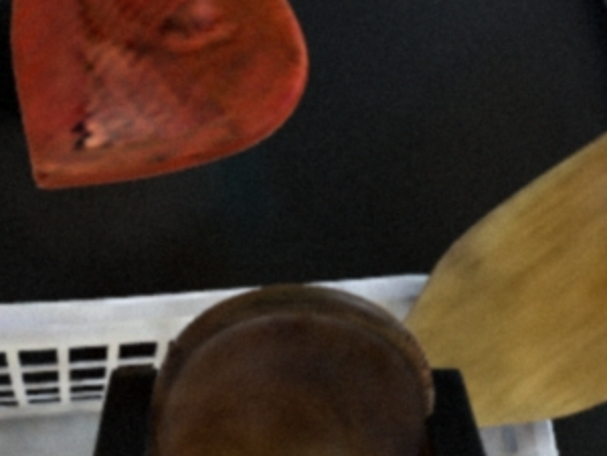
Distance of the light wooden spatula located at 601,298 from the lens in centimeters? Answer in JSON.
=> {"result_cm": 25.0}
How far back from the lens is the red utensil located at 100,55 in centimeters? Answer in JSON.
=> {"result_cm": 17.1}
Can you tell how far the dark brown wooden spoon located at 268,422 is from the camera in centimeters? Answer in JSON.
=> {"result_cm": 14.6}
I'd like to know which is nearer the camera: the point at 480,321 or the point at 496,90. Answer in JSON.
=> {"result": "point at 480,321"}
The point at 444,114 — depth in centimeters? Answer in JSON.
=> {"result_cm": 42.1}
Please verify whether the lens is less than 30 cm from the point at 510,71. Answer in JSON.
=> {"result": false}
